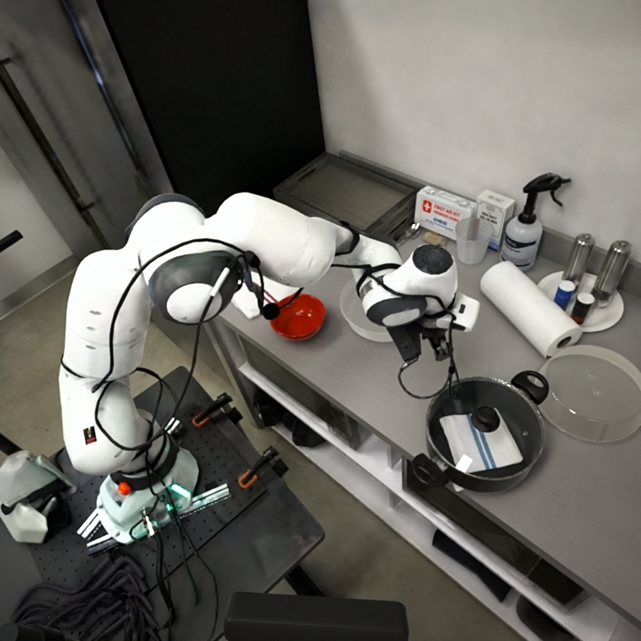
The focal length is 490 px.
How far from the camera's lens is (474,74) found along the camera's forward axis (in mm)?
1316

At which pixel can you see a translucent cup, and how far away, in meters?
[471,233], 1.549 meters

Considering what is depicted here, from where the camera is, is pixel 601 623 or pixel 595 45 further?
pixel 601 623

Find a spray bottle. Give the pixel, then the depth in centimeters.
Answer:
[521,251], 143.1 centimeters

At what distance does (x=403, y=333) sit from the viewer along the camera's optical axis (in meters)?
0.975

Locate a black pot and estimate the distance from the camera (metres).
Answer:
(441, 477), 1.007 metres

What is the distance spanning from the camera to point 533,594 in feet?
4.297

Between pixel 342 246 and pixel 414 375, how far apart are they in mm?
555

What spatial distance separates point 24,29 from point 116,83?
324 mm

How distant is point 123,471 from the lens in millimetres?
925

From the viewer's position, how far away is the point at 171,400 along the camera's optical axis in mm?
1263

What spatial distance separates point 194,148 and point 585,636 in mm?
1697

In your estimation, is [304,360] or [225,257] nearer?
[225,257]

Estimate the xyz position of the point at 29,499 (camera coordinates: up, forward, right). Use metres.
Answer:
(-0.383, 1.052, -0.625)

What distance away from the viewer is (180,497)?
41.05 inches

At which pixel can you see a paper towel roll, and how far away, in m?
(515,303), 1.314 m

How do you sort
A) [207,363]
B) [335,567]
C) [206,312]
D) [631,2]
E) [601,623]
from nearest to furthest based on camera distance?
[206,312] → [631,2] → [601,623] → [335,567] → [207,363]

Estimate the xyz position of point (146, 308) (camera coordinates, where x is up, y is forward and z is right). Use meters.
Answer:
(0.016, 0.695, -0.246)

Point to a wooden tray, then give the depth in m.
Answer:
(405, 208), 1.641 m

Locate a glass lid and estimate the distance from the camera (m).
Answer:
[485,441], 1.020 m

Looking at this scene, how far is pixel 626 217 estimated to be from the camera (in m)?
1.279

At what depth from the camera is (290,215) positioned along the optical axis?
2.270ft

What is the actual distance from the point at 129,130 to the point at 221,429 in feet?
2.690
